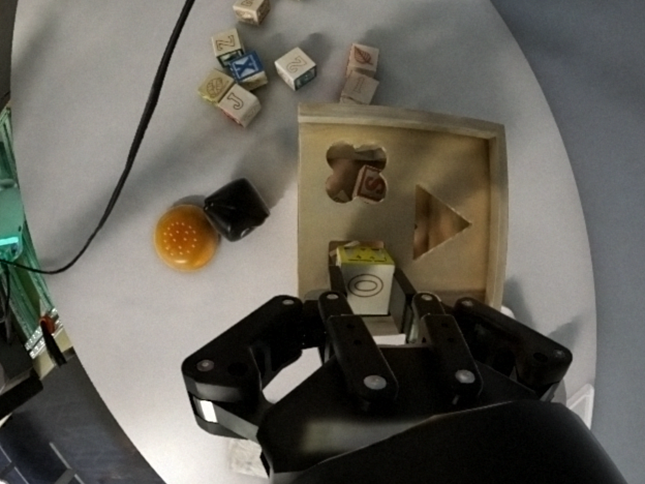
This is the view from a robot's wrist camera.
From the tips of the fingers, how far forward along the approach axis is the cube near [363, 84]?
14.5 centimetres.
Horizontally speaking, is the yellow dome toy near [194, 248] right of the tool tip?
No.
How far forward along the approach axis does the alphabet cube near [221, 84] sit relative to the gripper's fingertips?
14.3 centimetres.
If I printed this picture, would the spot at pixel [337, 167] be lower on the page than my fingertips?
No.
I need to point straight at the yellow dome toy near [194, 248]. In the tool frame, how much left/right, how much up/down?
Left 15.3 centimetres / down 1.8 centimetres.
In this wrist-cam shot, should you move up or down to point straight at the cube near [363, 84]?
Up.
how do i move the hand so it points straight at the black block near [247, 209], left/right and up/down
Left 8.8 centimetres / up 2.6 centimetres.
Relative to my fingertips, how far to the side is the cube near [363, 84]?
Right 1.9 centimetres.
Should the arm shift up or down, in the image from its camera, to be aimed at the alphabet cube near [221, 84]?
Up.
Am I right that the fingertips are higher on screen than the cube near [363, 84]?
No.
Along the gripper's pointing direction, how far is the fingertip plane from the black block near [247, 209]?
10.1 centimetres.
